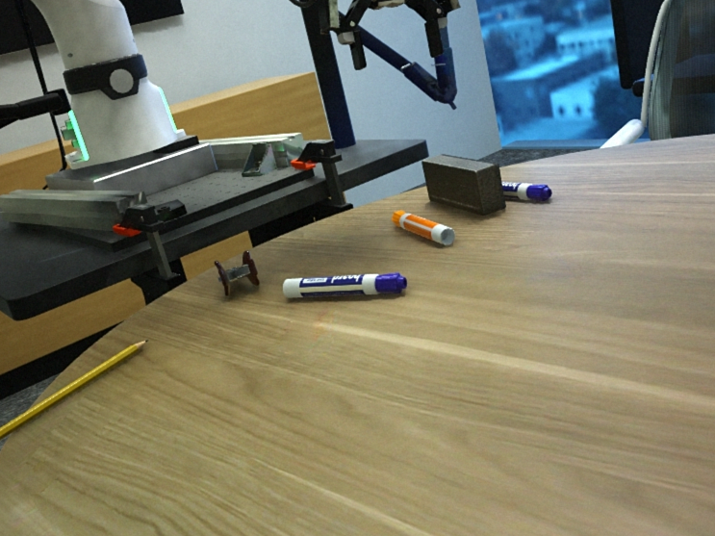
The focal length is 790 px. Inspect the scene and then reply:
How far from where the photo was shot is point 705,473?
1.217ft

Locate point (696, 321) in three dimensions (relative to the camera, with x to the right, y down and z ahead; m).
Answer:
(0.219, 0.035, 0.513)

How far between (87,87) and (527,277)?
0.783 meters

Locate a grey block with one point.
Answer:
(486, 192)

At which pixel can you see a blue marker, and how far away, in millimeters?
[354, 285], 693 millimeters

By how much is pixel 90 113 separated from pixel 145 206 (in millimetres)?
351

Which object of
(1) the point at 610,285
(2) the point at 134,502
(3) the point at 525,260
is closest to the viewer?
(2) the point at 134,502

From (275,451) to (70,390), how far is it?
240 millimetres

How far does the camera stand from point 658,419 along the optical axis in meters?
0.421

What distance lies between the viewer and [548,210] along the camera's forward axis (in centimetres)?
80.9

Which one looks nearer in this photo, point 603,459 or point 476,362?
point 603,459

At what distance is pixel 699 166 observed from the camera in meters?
0.829

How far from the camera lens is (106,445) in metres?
0.541

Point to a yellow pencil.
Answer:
(98, 370)

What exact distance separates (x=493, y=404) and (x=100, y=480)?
24.9 centimetres

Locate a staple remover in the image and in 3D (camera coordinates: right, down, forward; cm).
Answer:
[245, 268], at (-11.0, 0.0, 78.3)

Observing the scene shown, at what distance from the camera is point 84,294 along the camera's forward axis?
88.5cm

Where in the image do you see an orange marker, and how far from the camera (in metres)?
(428, 227), 0.795 metres

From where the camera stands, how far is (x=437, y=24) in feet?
2.792

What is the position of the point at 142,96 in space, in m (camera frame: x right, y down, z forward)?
(-0.323, -0.258, 1.192)

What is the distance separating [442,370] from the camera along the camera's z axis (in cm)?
53.0

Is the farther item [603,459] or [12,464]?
[12,464]
